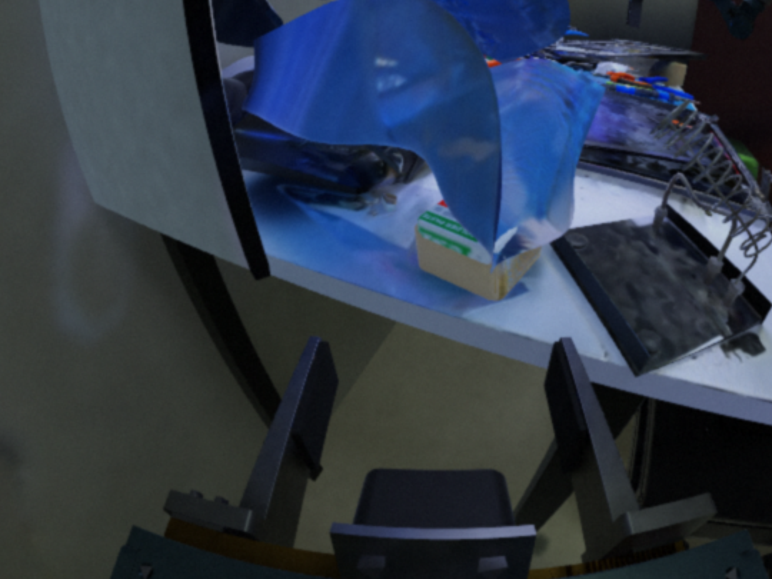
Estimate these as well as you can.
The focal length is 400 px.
(1) Tell me how much farther the gripper must advance to line up with the point at (765, 177). Report lengths in cm.
Solution: 18.3
(2) Quick one: depth of the point at (625, 245), in cm?
Solution: 23.5
(3) left/right distance from the fingertips to the point at (625, 245)
Report lengths in cm. Positive means right.
Solution: 11.7
(4) lateral delta fingertips to the point at (685, 323)
Report lengths in cm. Positive means right.
Solution: 13.0
(5) How far must you still advance to be level with the point at (685, 323), in cm?
Solution: 3.7
(6) Left or right of the gripper: the point at (765, 177)?
Solution: right
